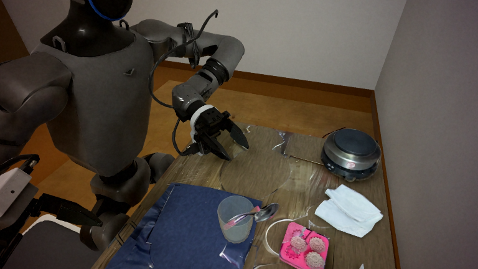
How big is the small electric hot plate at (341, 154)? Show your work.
Physical size: about 14.4 cm
Edges: (325, 141), (377, 167)
Size in pixels = sqrt((377 - 325)^2 + (167 - 141)^2) = 58 px
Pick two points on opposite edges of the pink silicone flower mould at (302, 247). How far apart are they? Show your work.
Physical size: about 8.7 cm
Edges: (282, 241), (326, 256)
Size in pixels = sqrt((326 - 282)^2 + (256 - 241)^2) = 46 px
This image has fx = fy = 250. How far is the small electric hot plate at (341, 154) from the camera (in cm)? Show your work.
Depth = focal length * physical size / size in pixels = 250 * 14.4 / 58 = 62.1 cm
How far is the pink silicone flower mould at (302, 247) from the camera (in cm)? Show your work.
Depth = focal length * physical size / size in pixels = 250 * 8.7 / 46 = 47.3 cm
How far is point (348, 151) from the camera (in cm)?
63.2
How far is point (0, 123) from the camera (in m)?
0.337
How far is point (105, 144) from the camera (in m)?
0.495
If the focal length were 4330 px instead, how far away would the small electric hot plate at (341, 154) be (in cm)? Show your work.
Depth = focal length * physical size / size in pixels = 4330 * 14.4 / 58 = 1075.0 cm
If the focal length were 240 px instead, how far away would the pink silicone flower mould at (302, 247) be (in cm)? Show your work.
Depth = focal length * physical size / size in pixels = 240 * 8.7 / 46 = 45.4 cm
